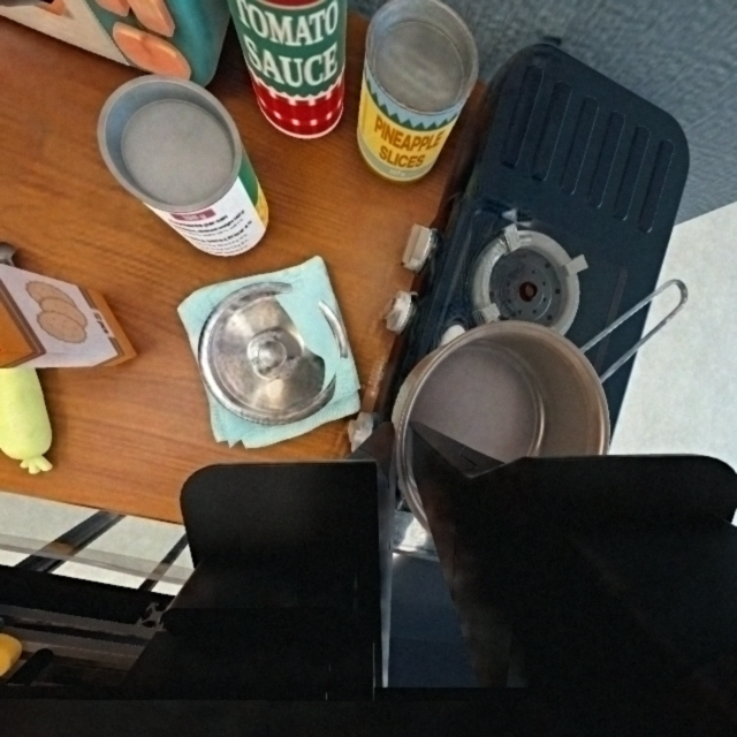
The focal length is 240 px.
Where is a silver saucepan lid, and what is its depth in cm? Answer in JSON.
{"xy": [247, 348], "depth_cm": 16.6}
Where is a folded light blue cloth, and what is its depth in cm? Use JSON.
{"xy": [305, 312], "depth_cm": 17.0}
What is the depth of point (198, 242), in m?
0.16
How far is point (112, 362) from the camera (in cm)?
16.1
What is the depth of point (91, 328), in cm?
14.6
